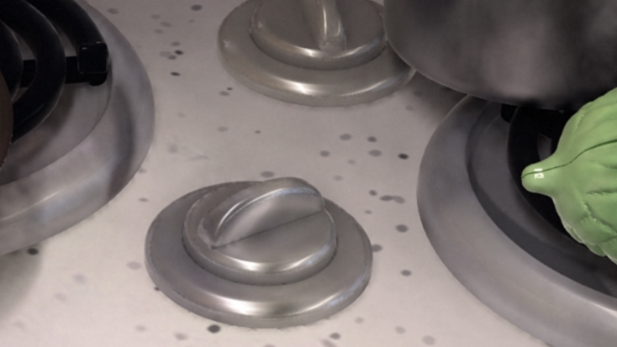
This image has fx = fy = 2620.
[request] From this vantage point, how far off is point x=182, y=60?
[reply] 26 inches
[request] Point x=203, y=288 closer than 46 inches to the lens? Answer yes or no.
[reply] yes
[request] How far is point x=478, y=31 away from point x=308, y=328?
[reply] 3 inches
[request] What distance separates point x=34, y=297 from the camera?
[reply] 23 inches
